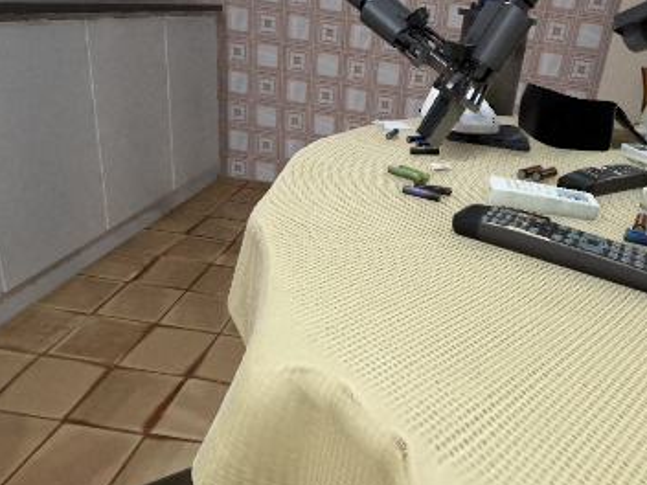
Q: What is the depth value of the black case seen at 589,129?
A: 79cm
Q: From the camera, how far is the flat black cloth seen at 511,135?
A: 81cm
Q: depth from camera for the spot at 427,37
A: 87cm
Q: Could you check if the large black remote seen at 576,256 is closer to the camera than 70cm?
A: yes
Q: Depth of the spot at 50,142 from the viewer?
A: 173cm
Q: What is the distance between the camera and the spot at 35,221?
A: 174cm
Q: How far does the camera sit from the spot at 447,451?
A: 26cm
